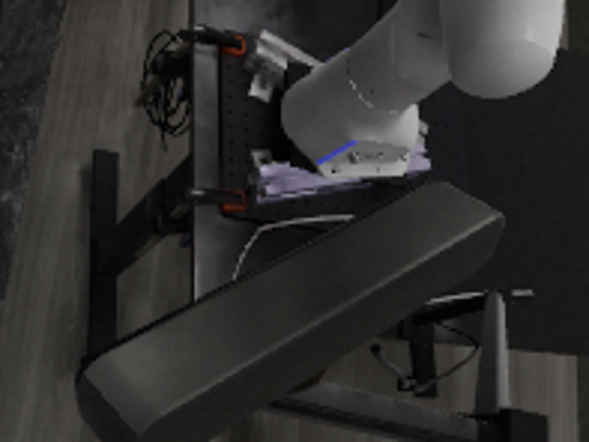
* **camera range to the spot at pixel (420,374):** 2.1 m
* **the spot at pixel (195,410) camera distance:** 0.2 m
* **the spot at pixel (100,165) z-depth:** 1.8 m
* **the spot at pixel (452,117) depth from viewpoint:** 1.3 m
